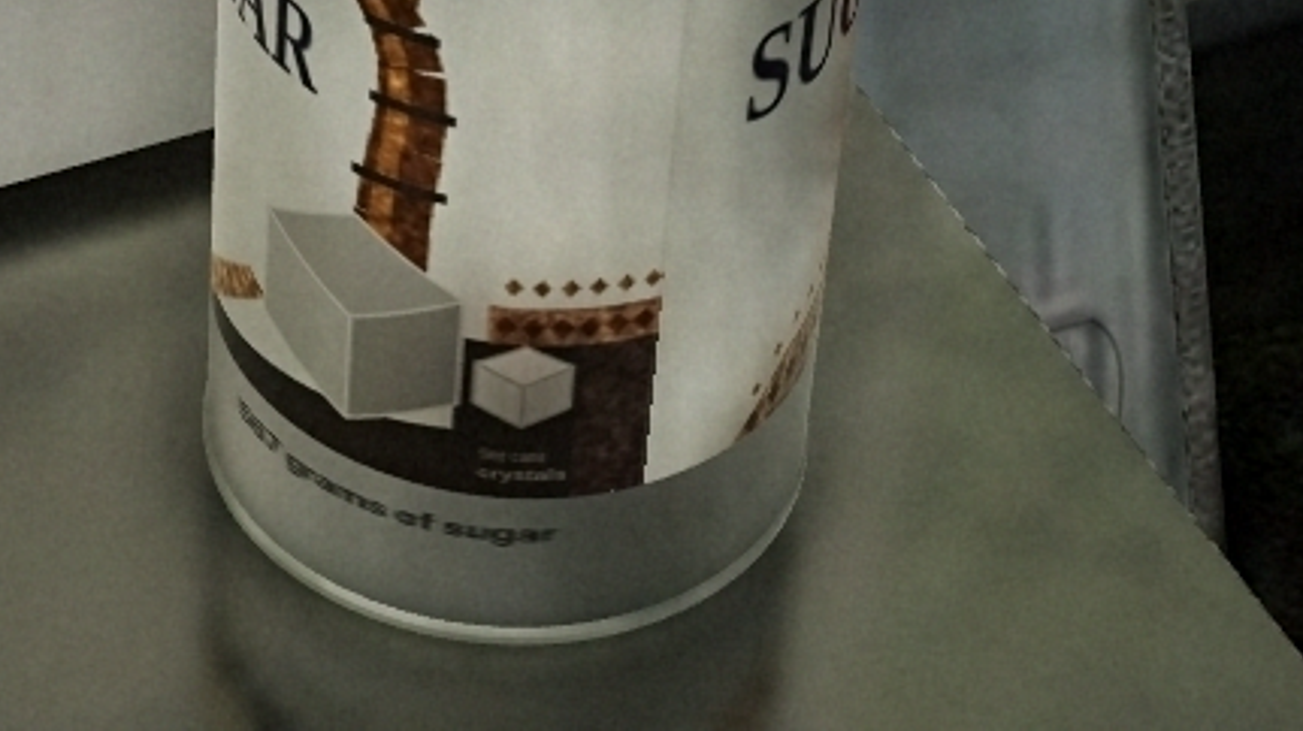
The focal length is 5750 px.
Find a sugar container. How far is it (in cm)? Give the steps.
Location: (503, 89)
Opposite edges: (218, 69), (848, 88)
Apparent size = √((848 - 218)² + (88 - 69)²) = 630 px
Physical size ≈ 7.4 cm
Depth = focal length × physical size / apparent size = 5750 × 7.4 / 630 = 67.5 cm
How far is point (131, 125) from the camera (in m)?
0.756
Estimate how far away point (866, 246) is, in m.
0.768
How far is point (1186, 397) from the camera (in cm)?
129.1
